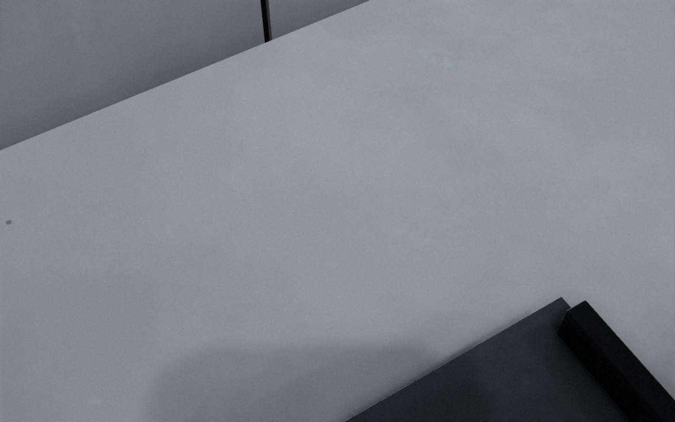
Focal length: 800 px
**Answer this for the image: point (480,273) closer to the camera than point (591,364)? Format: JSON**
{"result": false}

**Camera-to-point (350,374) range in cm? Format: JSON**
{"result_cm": 30.4}

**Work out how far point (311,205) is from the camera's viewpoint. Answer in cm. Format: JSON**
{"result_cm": 35.1}

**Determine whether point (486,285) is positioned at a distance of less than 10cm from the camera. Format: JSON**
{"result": false}

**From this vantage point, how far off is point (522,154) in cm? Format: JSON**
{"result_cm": 36.8}

